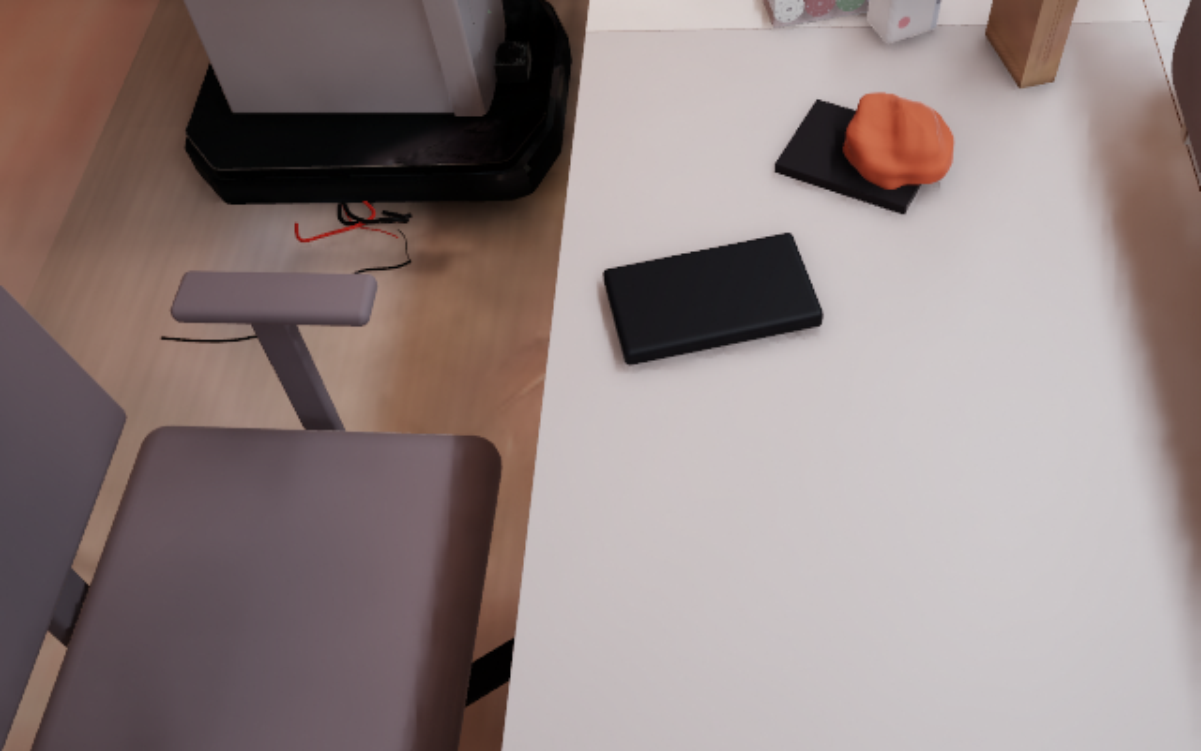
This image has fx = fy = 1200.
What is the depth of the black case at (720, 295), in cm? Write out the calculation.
True size ~ 21.1 cm
Edge pixels: (613, 318), (810, 277)
Size in pixels = sqrt((810 - 613)**2 + (318 - 277)**2) = 201 px
Depth = focal length * true size / size in pixels = 1200 * 21.1 / 201 = 126.0 cm
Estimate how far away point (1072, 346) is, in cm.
120.7
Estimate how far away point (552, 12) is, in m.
2.582
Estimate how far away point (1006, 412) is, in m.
1.168
